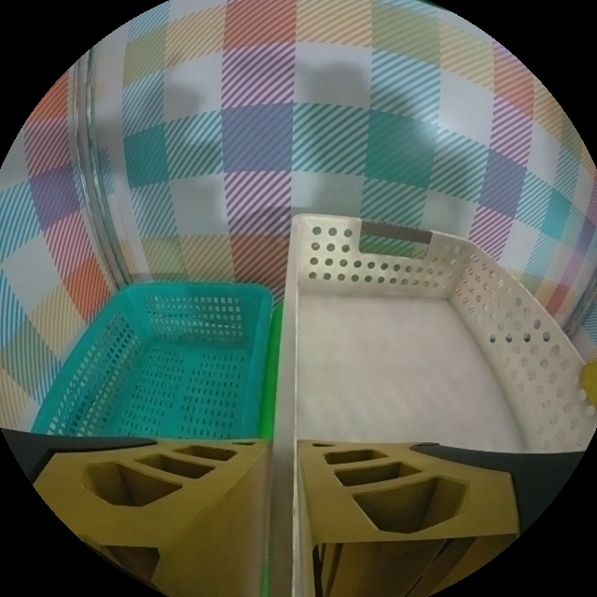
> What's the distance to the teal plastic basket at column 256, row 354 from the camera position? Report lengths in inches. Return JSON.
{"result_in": 8.2}
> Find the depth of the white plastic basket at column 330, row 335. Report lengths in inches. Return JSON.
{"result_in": 7.5}
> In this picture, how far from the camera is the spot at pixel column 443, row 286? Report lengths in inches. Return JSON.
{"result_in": 12.4}
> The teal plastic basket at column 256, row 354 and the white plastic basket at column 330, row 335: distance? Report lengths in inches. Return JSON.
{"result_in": 2.9}
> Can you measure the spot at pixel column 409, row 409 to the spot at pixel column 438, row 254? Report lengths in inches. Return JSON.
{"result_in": 6.5}
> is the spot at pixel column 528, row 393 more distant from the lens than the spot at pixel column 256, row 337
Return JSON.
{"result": false}
